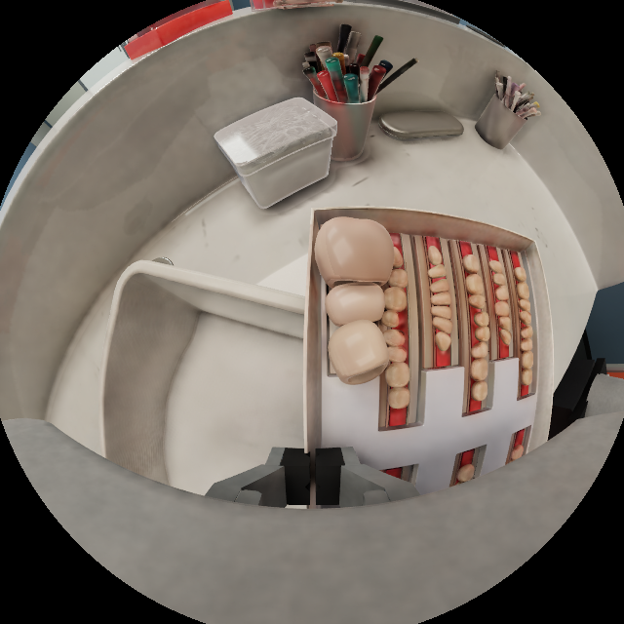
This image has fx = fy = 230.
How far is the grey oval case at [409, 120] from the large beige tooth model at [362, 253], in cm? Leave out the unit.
33.9
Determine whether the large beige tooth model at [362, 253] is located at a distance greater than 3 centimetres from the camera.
yes
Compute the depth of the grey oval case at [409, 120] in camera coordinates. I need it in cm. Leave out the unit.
23.3
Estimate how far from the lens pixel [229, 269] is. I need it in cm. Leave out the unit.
23.0
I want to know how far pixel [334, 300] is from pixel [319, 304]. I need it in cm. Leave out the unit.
1.5
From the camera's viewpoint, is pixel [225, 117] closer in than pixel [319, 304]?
no
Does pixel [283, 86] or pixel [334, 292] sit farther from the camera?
pixel [283, 86]
